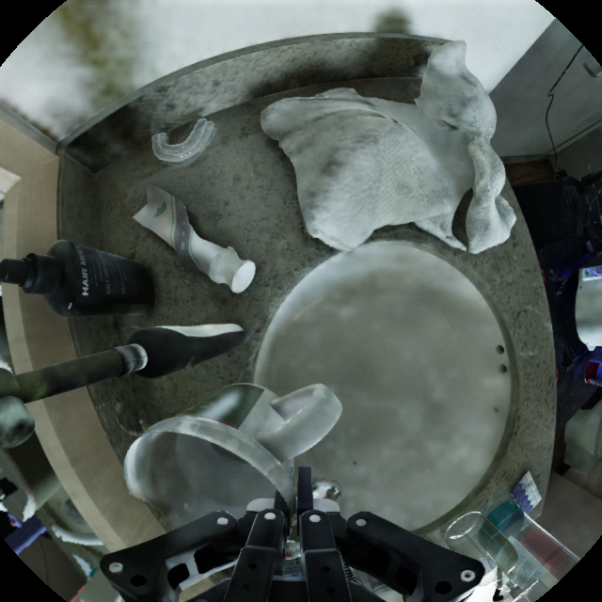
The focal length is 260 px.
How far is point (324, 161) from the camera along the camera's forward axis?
0.203 m

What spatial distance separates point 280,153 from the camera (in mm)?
259

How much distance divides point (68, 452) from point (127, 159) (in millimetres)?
332

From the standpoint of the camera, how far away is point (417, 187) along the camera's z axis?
0.719 feet

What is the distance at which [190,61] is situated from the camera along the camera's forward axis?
18.0cm

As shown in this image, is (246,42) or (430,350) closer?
(246,42)

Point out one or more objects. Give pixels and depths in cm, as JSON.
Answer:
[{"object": "white towel", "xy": [406, 157], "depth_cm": 20.3}, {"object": "clear bottle", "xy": [482, 533], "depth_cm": 19.6}, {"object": "clear dental retainer", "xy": [198, 143], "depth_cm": 24.9}, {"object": "black bottle", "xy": [82, 274], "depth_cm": 13.9}, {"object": "white toothpaste tube", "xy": [181, 233], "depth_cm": 23.9}]

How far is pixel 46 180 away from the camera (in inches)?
6.16

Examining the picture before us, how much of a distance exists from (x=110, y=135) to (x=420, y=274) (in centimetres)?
43.1

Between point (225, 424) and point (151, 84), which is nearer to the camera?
point (225, 424)

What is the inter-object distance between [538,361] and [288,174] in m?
0.417

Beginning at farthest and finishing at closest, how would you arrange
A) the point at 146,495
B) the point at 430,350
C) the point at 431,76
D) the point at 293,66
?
the point at 430,350 > the point at 293,66 > the point at 431,76 > the point at 146,495

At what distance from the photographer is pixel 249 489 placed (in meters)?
0.158

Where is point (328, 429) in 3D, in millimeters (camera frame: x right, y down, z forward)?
(12, 57, 107)

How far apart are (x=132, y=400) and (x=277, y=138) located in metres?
0.324

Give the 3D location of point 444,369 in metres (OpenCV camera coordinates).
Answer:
(0.228, 0.108, 0.365)

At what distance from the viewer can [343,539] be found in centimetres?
7.1

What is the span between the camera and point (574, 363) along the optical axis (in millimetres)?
335
